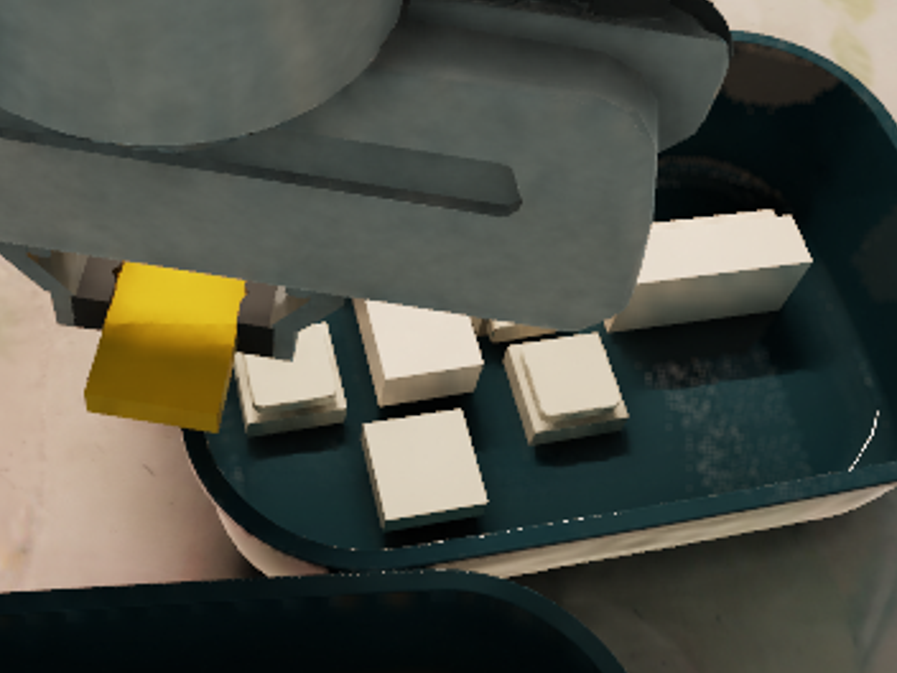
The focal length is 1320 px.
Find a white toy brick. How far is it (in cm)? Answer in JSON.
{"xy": [444, 480], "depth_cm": 39.7}
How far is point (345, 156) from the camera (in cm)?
25.1
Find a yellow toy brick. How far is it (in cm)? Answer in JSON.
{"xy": [174, 340], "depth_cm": 31.6}
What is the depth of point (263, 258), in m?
0.276
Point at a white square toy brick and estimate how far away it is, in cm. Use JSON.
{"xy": [577, 404], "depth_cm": 41.6}
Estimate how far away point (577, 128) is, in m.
0.232
